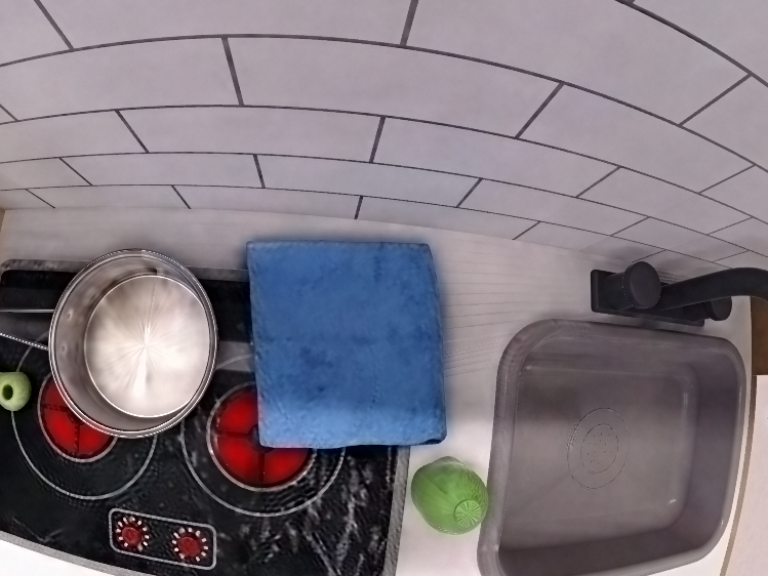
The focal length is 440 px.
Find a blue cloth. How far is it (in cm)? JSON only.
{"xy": [358, 302], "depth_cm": 23.2}
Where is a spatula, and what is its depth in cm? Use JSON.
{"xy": [1, 387], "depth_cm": 21.8}
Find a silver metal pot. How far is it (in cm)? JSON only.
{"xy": [125, 352], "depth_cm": 23.3}
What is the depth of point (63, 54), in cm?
10.0
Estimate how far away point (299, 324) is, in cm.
23.1
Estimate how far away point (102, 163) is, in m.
0.18
